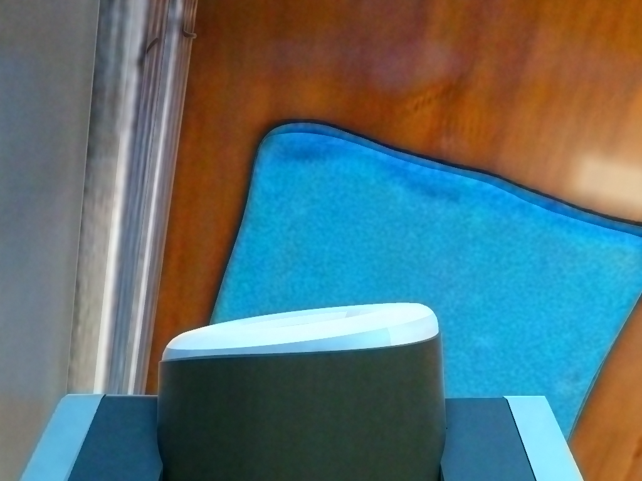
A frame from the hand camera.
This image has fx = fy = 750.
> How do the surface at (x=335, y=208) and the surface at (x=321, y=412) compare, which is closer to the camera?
surface at (x=321, y=412)
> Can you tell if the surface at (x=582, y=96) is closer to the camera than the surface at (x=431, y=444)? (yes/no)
No
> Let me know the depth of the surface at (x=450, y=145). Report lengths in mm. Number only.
198
